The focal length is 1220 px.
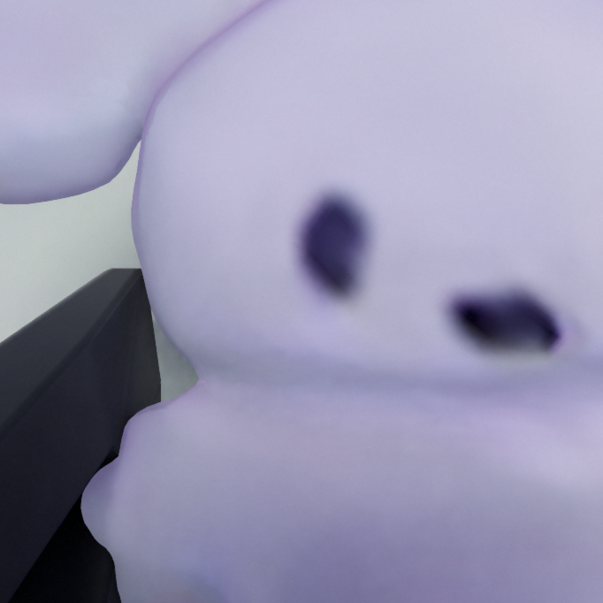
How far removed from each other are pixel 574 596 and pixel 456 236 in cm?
2.4

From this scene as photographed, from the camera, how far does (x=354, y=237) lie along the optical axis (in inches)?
3.02

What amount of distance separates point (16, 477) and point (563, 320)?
0.03 meters

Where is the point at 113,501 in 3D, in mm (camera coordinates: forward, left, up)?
(88, 13, -14)

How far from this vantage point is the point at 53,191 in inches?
3.61

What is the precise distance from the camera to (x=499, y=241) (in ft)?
0.24

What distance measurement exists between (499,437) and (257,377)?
17 mm

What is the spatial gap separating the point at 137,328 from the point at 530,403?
0.03 metres

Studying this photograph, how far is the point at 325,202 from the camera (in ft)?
0.25

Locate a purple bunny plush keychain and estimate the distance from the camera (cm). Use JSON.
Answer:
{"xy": [416, 143], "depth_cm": 7.3}

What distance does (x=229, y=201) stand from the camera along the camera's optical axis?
0.08 metres

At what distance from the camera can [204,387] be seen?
91mm

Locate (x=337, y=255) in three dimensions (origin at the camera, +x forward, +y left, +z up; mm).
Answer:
(77, -2, 3)

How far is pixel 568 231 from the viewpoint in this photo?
0.238 ft

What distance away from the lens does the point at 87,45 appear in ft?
0.29
